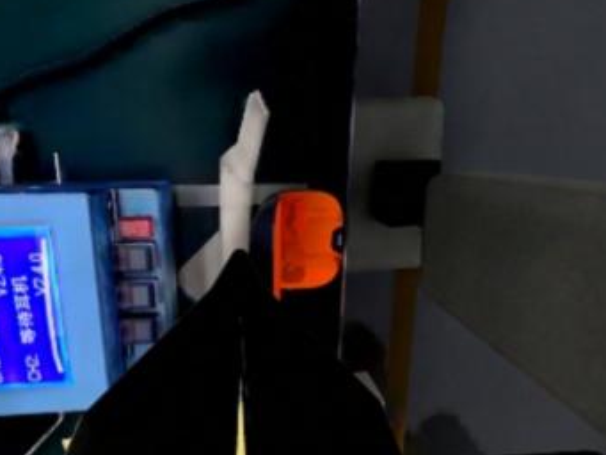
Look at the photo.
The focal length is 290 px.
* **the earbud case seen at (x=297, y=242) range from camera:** 6.4 inches
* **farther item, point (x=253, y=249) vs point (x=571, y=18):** point (x=571, y=18)
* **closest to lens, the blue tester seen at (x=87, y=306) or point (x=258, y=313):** point (x=258, y=313)
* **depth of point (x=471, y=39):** 37.1 inches
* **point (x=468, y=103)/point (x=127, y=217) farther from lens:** point (x=468, y=103)
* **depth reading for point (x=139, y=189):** 4.9 inches
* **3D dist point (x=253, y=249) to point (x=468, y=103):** 43.9 inches
